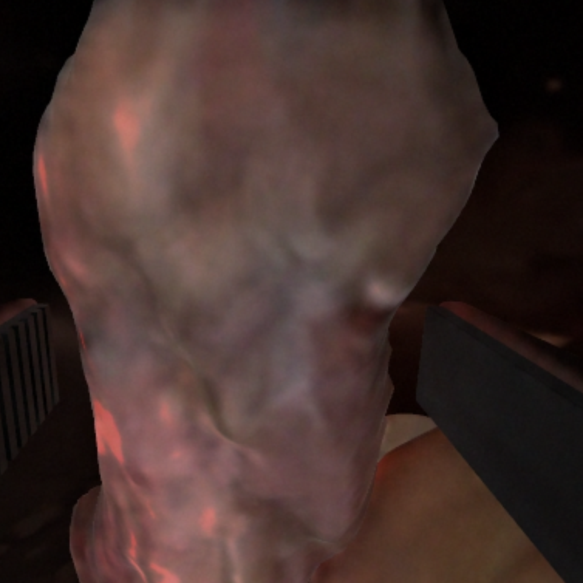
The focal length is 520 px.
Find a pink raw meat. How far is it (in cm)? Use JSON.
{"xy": [303, 194], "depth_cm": 8.1}
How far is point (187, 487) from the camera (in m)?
0.116
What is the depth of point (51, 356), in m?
0.101
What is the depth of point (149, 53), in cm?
8.4
